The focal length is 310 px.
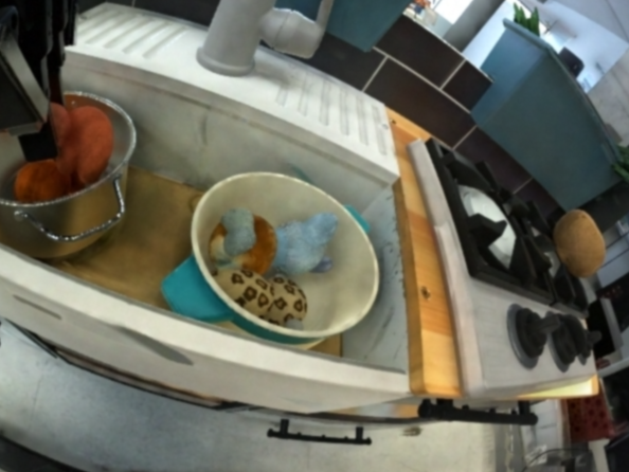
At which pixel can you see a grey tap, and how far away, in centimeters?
(304, 39), 19.0 centimeters

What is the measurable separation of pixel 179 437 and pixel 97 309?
0.577 m

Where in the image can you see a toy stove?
(508,355)

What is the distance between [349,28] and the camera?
0.220 metres

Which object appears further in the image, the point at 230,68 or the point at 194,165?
the point at 194,165

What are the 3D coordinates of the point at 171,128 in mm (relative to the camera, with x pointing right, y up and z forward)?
(-111, 86, 217)

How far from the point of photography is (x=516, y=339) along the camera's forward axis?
0.569ft

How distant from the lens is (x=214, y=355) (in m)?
0.117

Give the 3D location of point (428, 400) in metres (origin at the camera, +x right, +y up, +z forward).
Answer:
(0.091, -0.126, 0.208)

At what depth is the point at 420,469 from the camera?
0.689 metres

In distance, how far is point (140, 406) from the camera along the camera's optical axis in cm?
49.3

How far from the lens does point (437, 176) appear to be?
23.9 cm

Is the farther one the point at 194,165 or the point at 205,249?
the point at 194,165

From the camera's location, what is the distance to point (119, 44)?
0.583 ft

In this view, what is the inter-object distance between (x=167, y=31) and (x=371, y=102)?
0.210m

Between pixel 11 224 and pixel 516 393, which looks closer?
pixel 11 224

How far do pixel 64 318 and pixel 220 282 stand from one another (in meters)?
0.091

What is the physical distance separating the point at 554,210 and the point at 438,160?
0.328 meters

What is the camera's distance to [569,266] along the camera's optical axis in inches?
10.31
